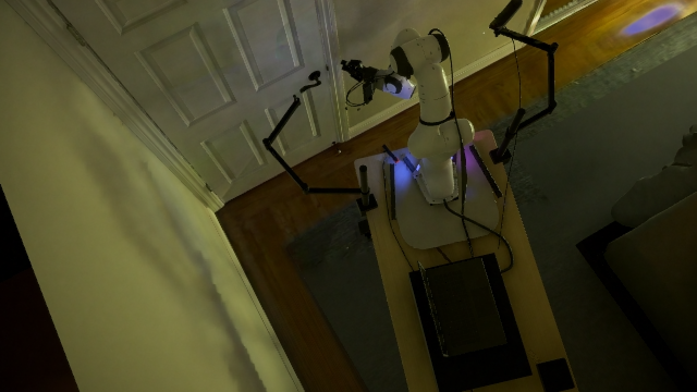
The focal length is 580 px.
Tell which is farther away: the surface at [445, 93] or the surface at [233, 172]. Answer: The surface at [233, 172].
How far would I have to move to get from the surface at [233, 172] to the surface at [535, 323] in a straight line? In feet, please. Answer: 5.8 feet.
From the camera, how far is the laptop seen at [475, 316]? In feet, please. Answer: 7.3 feet.
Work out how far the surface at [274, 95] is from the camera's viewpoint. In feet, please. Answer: 9.0 feet.
